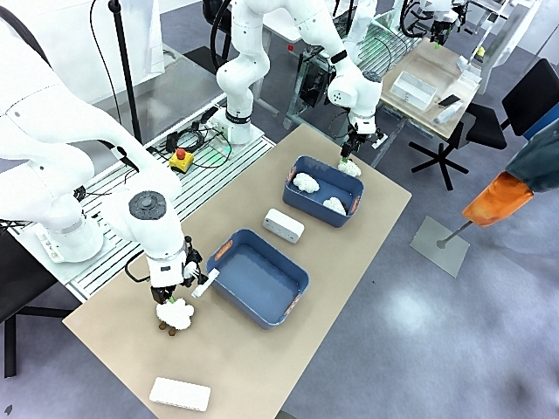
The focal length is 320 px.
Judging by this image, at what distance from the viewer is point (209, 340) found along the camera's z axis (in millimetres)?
902

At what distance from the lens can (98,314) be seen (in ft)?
2.888

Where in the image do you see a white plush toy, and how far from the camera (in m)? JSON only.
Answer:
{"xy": [180, 319], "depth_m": 0.882}

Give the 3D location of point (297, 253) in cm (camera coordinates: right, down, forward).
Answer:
(6.3, 15.4, 111.5)

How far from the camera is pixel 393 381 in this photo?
1794mm

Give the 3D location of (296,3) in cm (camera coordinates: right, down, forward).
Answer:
(5.2, -62.3, 96.6)

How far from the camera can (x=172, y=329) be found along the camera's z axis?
880mm

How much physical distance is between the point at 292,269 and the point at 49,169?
2.328 feet

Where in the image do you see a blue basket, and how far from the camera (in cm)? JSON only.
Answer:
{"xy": [262, 292], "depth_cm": 99.7}

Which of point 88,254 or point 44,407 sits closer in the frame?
point 88,254

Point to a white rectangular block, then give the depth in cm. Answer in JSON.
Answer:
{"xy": [198, 396], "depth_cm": 76.3}

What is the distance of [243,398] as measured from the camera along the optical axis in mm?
840

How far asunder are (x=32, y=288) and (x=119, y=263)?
0.462m

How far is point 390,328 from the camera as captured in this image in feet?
6.448

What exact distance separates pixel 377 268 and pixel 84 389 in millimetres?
1788

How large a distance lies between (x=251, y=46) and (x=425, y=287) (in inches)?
74.06

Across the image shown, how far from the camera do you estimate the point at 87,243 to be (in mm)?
1039

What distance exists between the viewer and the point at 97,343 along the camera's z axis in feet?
2.762

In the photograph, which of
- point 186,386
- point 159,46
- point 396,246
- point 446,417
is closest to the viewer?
point 186,386

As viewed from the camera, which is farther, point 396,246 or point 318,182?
point 396,246
